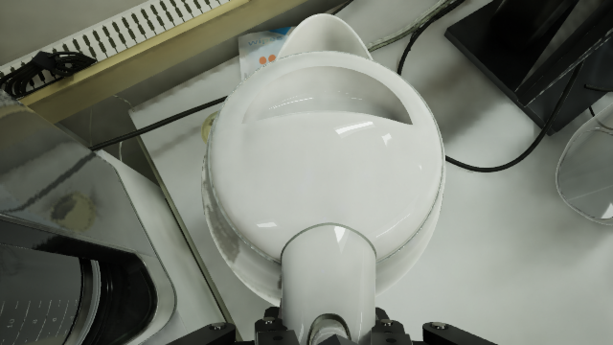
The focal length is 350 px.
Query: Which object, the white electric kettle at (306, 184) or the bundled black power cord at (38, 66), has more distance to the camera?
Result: The bundled black power cord
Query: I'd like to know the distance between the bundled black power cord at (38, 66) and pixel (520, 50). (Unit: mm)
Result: 676 millimetres
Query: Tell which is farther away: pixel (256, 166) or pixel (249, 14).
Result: Pixel (249, 14)
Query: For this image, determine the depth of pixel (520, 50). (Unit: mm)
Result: 580 millimetres
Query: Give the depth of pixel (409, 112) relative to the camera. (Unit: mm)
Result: 151 millimetres
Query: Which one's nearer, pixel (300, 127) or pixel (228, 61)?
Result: Pixel (300, 127)
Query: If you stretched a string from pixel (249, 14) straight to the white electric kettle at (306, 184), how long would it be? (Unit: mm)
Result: 417 millimetres
